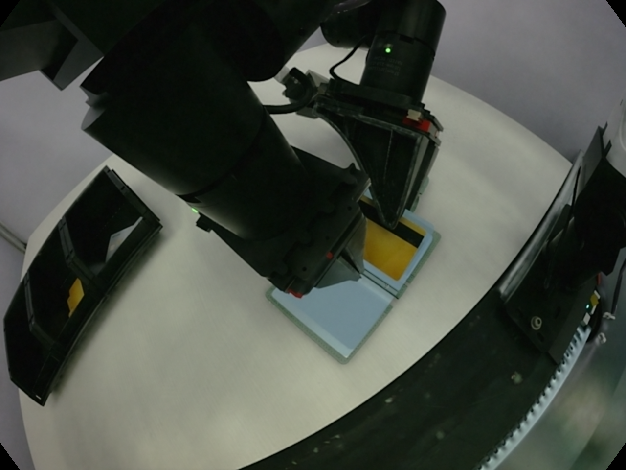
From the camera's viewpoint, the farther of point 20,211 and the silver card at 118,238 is point 20,211.
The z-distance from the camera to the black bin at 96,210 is 33.0 centimeters.
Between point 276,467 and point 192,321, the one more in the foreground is point 276,467.
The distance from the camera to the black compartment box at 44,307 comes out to 22.4 centimeters.
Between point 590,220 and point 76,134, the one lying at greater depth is point 76,134.
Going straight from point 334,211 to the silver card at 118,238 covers 37.2 centimeters.
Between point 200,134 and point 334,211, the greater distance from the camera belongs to point 334,211.
